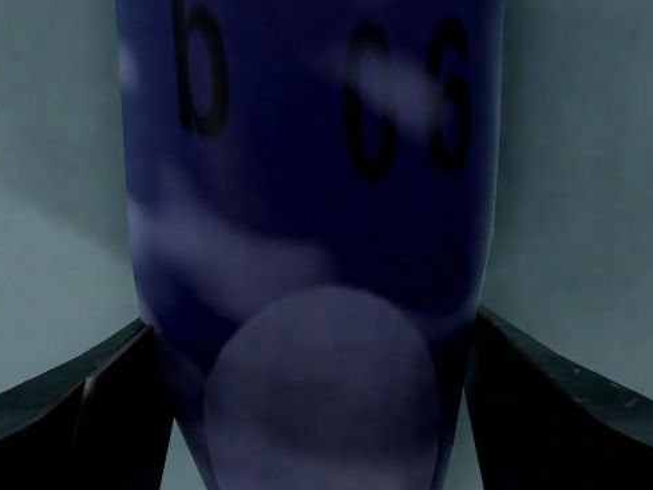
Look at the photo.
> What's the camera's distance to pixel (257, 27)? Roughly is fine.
9cm
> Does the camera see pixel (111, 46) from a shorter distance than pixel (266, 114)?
no
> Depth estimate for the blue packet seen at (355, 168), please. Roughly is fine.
9cm
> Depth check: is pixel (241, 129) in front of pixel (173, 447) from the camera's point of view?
yes
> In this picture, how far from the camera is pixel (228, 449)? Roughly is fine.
12cm
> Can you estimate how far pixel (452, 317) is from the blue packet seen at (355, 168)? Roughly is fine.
4cm
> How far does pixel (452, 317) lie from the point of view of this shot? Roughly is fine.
11cm
